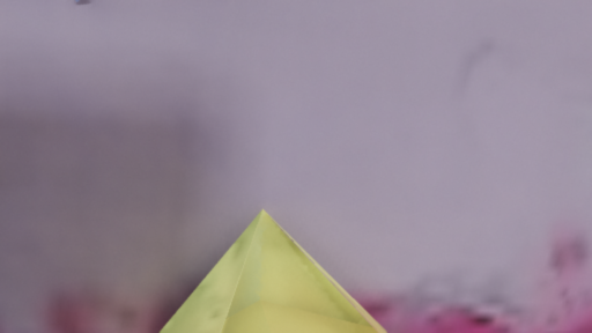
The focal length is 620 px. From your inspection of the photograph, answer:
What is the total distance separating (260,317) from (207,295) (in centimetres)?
1.2

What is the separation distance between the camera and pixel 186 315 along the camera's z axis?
11.2 cm

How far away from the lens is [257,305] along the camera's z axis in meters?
0.118

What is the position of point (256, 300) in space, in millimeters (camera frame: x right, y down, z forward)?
(-8, 25, 118)

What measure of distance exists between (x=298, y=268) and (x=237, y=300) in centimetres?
1.3

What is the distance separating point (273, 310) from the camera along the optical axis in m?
0.118

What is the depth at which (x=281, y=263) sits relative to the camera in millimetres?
117

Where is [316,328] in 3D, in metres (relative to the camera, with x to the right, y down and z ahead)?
(0.004, 0.031, 0.120)

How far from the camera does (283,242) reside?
11.6 cm

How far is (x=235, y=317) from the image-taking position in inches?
4.63

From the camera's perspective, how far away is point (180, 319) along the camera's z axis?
0.113 m

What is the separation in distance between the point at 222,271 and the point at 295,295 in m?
0.017

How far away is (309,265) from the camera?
11.9cm

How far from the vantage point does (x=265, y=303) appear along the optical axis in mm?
119

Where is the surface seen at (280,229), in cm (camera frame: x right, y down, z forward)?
(-0.3, 1.2, 11.5)
